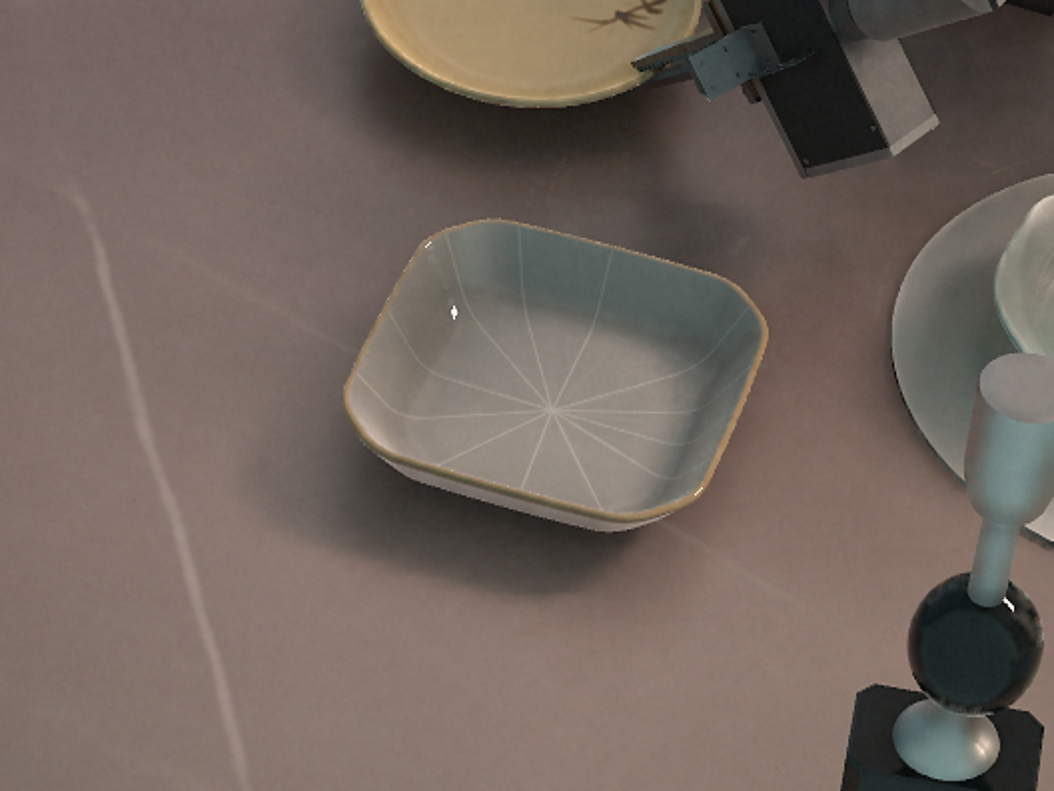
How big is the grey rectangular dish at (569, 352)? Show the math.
Actual span: about 20.0 cm
Opposite edges: (375, 323), (734, 426)
Span in pixels = sqrt((734 - 375)^2 + (426 - 323)^2) = 373 px
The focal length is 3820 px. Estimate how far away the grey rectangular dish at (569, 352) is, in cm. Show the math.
Distance = focal length * actual span / span in pixels = 3820 * 20.0 / 373 = 204.8 cm
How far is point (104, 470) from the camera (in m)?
2.012
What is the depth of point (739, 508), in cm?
201.2
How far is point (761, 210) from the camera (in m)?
2.180
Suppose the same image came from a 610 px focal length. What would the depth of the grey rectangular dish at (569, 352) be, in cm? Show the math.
Distance = focal length * actual span / span in pixels = 610 * 20.0 / 373 = 32.7 cm
